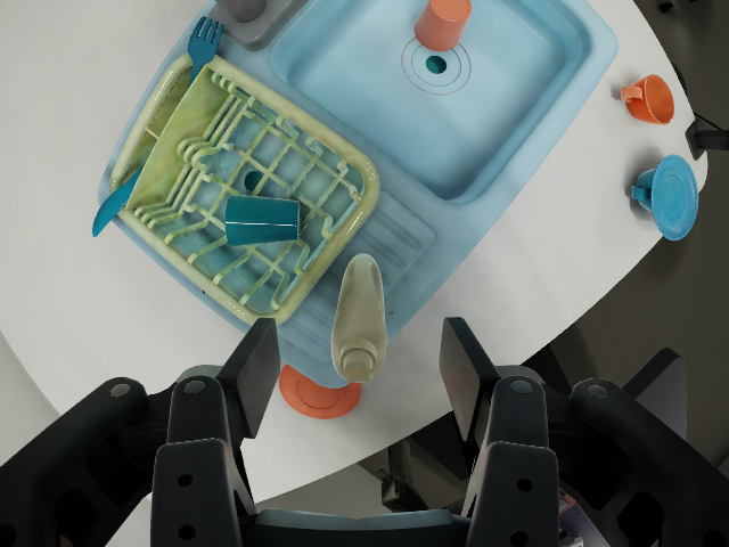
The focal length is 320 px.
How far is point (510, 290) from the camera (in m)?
0.322
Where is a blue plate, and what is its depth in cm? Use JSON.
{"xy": [674, 194], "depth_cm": 23.9}
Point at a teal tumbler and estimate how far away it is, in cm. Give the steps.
Position in the image: (277, 219)
Endpoints: (263, 197), (263, 243)
Span in pixels = 243 − 197 = 46 px
Real span ≈ 3.5 cm
Distance = focal length × real span / span in pixels = 320 × 3.5 / 46 = 24.3 cm
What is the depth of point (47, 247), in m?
0.314
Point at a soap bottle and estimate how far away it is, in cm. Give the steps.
Position in the image: (366, 323)
Endpoints: (334, 317), (384, 317)
Span in pixels = 384 − 334 = 50 px
Real span ≈ 2.4 cm
Distance = focal length × real span / span in pixels = 320 × 2.4 / 50 = 15.4 cm
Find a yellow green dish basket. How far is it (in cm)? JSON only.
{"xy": [183, 115], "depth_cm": 18.8}
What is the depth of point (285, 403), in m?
0.369
